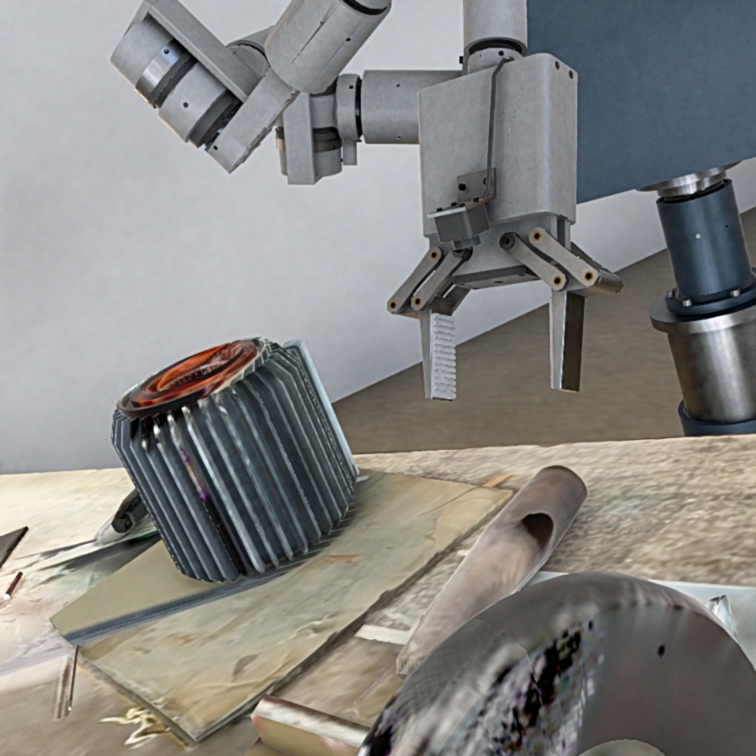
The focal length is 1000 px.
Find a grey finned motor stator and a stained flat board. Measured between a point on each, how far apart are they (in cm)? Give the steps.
Grey finned motor stator: pixel (288, 475), depth ≈ 73.2 cm
Stained flat board: pixel (180, 631), depth ≈ 70.7 cm
Gap in the image plane ≈ 13.2 cm
Depth gap = 73.2 - 70.7 = 2.5 cm
Distance = √(gap in the image plane² + depth gap²) = √(13.2² + 2.5²) = 13.4 cm
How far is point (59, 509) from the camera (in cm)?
106.0
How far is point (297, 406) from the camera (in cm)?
74.7
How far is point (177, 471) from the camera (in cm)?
71.1
